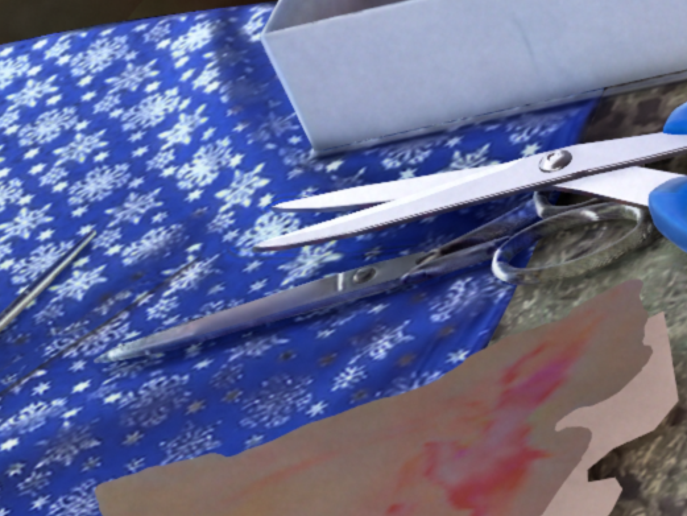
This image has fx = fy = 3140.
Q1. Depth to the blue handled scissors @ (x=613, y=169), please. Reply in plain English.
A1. The camera is separated from the blue handled scissors @ (x=613, y=169) by 100.4 centimetres.

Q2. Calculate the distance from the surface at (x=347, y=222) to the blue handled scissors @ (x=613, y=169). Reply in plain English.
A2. The direct distance between the surface at (x=347, y=222) and the blue handled scissors @ (x=613, y=169) works out to 9.3 centimetres.

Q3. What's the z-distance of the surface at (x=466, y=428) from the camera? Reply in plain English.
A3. In this image, the depth of the surface at (x=466, y=428) is roughly 87.3 centimetres.

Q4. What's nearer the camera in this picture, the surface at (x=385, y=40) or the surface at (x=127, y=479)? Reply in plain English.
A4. Looking at the surface at (x=385, y=40) and the surface at (x=127, y=479), the camera sits closer to the surface at (x=127, y=479).

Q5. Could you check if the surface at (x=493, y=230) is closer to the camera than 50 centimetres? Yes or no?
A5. No

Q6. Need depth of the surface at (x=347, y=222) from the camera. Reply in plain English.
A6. The camera sees the surface at (x=347, y=222) at a depth of 103.7 centimetres.

